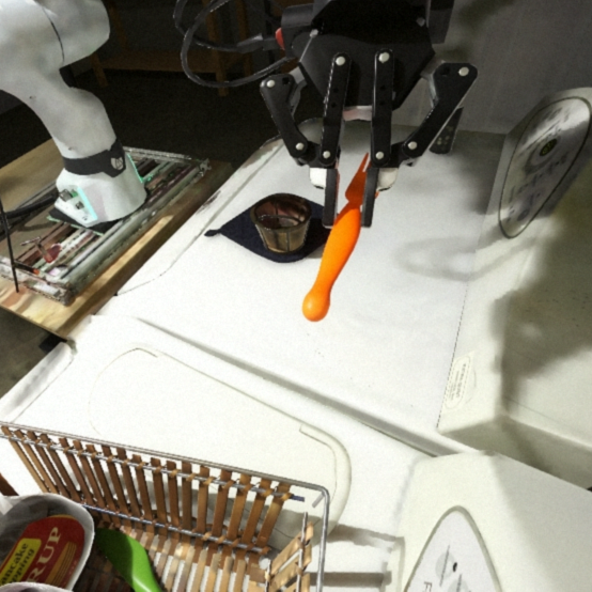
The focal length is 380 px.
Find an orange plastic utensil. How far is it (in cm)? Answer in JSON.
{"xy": [340, 247], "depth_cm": 23.7}
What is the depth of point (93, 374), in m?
0.490
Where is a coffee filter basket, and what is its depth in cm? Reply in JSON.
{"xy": [289, 238], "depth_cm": 55.8}
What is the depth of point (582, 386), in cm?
32.8
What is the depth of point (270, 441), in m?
0.395
